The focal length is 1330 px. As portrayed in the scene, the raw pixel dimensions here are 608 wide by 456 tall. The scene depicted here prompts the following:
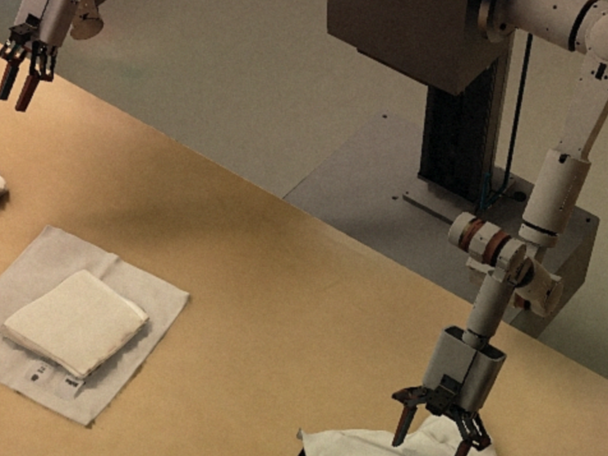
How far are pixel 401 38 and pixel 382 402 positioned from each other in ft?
1.996

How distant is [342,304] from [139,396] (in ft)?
1.190

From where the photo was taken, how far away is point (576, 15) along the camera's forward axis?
2.011 m

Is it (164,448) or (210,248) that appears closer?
(164,448)

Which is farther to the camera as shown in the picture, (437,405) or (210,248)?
(210,248)

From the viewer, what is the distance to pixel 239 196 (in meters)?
2.313

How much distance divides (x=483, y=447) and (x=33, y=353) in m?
0.744

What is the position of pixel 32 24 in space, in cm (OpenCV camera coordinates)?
(-43.1, -32.2, 212.2)

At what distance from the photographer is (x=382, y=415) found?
199.9cm

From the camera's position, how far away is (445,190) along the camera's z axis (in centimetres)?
275.3

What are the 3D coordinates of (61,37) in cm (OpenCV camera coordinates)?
(-38.6, -30.3, 213.2)

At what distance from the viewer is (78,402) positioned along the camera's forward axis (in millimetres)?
2005

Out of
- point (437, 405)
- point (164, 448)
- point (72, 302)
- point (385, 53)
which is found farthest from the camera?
point (385, 53)

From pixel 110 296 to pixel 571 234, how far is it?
41.77 inches

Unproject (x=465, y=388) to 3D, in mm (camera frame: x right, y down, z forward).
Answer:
(209, 209, 1726)

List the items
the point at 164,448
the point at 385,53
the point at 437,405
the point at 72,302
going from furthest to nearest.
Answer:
the point at 385,53 → the point at 72,302 → the point at 164,448 → the point at 437,405

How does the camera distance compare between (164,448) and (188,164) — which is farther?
(188,164)

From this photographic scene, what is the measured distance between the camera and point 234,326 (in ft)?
6.939

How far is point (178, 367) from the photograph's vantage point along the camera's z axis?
6.754ft

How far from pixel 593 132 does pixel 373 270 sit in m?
0.440

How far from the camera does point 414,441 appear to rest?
1.907 meters

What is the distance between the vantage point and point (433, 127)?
268.3cm

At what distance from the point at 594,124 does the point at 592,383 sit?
15.71 inches
